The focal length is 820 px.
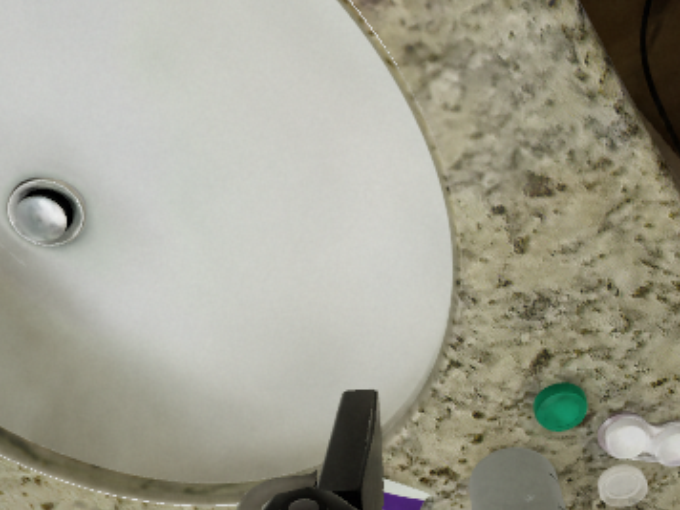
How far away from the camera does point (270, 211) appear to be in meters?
0.59

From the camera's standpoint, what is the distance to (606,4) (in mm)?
1179

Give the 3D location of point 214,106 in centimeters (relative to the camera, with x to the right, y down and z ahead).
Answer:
(-8.2, -9.9, 55.1)

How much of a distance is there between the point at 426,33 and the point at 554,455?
286 mm

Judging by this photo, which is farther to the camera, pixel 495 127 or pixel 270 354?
pixel 270 354

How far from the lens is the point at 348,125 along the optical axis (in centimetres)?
51.5

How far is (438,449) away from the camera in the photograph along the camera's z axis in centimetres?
52.1

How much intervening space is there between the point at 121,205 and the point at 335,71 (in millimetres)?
217

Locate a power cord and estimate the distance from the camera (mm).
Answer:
(652, 90), 1004 mm

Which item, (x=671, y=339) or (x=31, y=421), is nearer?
(x=671, y=339)

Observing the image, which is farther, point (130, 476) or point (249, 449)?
point (249, 449)

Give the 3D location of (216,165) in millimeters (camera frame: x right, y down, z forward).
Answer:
(-85, -63, 582)

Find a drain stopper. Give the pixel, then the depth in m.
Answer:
(39, 216), 0.616 m

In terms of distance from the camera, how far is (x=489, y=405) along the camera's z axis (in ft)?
1.65

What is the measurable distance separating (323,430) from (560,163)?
0.890ft

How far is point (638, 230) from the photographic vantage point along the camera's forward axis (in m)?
0.44

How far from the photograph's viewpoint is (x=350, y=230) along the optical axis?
22.30 inches

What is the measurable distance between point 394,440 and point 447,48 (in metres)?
0.25

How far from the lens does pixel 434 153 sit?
424 millimetres
